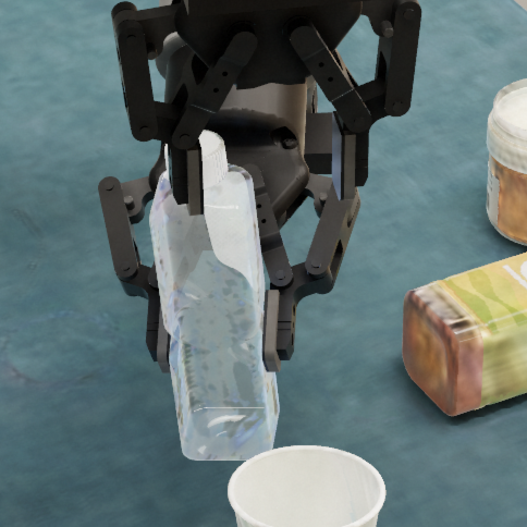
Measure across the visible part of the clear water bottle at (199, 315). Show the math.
Physical size ≈ 5.1 cm
Endpoints: (163, 320), (263, 308)
Apparent size = sqrt((263 - 163)^2 + (320 - 308)^2) = 101 px
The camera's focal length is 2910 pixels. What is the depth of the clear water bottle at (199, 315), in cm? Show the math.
Depth = focal length * physical size / apparent size = 2910 * 5.1 / 101 = 146.9 cm
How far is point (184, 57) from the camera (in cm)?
152.0
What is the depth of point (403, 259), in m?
1.715
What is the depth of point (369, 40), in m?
1.932
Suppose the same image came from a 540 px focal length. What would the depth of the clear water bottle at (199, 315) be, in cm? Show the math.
Depth = focal length * physical size / apparent size = 540 * 5.1 / 101 = 27.3 cm
